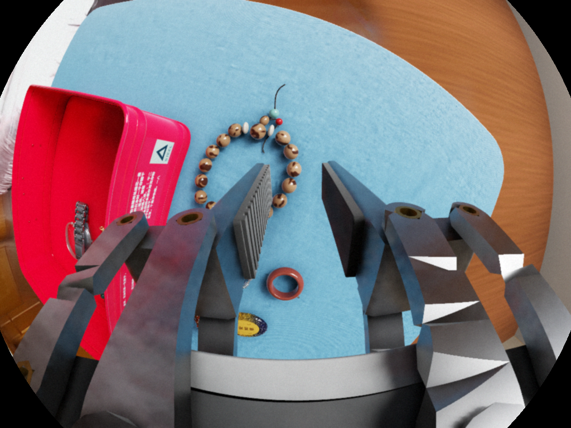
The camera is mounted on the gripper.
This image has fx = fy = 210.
Query: Report the depth value at the red brown ring near (285, 297). Give it in cm. Leave out the unit.
Result: 15.5
Query: Which object, the silver wristwatch near (81, 234) or the tan bead bracelet near (258, 131), has more distance to the camera?
Result: silver wristwatch
Query: Give me the range from the camera to the surface at (78, 127). Give it in cm. Leave out the unit.
Result: 14.6
